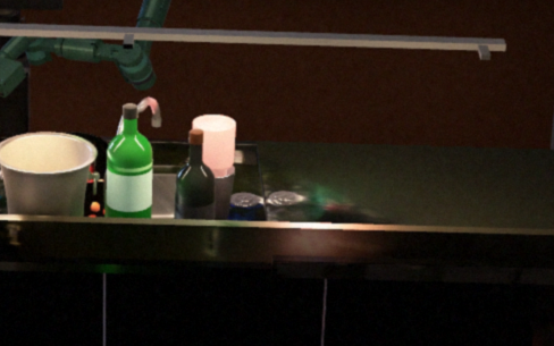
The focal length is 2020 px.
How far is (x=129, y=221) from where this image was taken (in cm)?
438.7

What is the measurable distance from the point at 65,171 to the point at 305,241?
548mm

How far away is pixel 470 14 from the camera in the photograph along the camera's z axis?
6.124m

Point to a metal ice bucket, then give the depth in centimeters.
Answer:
(28,174), 435.5 centimeters

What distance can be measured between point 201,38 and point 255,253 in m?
0.509

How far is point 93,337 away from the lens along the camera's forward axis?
5168 millimetres

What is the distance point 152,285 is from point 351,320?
51.6 cm

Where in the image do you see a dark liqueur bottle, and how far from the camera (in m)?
(190, 175), 4.435 m

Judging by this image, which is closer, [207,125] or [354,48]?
[207,125]

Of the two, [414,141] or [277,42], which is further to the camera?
[414,141]

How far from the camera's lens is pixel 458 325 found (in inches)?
203.70

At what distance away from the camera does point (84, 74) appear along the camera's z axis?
6.180 m

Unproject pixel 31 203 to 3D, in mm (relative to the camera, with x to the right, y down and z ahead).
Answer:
(-534, 67, 4397)

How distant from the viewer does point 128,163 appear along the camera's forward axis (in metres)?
4.388

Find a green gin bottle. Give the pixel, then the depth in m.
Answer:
(129, 142), 4.389 m

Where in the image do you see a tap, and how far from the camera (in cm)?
[141, 103], 457.2 cm

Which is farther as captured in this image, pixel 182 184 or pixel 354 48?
pixel 354 48

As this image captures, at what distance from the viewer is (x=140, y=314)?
5144 mm

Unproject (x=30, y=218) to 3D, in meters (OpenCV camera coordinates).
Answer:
(-0.535, 0.098, 4.383)

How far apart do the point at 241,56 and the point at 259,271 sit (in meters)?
1.800

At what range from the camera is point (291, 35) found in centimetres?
428.8
